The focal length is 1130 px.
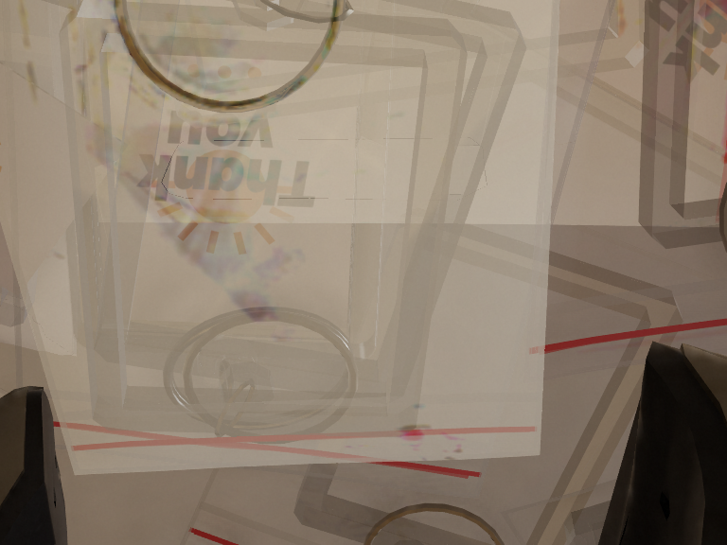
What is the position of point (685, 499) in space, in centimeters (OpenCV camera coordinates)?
(2.5, 1.8, 8.9)

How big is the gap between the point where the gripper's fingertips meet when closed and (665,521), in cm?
4.4

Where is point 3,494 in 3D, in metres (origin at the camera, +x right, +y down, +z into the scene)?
(-0.033, 0.020, 0.103)

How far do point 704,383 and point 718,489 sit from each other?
11mm

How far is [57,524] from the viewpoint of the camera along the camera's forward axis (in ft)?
0.381

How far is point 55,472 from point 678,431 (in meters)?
0.067

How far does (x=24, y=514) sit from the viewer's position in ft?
0.338

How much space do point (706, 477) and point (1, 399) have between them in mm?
69

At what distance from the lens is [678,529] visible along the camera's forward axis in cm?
9.2

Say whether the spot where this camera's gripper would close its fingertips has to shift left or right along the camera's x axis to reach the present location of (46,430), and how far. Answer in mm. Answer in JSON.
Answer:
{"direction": "left", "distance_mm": 29}

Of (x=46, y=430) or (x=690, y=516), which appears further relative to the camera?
(x=46, y=430)

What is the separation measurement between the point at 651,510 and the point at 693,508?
0.038 feet

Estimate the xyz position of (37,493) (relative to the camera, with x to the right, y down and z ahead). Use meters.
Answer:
(-0.030, 0.020, 0.105)

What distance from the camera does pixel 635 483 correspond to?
0.330 ft

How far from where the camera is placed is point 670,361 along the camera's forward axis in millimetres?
94

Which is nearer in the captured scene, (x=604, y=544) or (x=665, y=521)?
(x=665, y=521)

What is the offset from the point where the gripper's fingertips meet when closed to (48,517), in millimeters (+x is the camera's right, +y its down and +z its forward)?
(-26, 7, -21)

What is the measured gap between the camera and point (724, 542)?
8.0cm

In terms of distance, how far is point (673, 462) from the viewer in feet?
0.301

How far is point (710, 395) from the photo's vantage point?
9.0 cm

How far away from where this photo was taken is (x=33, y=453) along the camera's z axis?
0.108 m

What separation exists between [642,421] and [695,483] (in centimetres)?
1.1
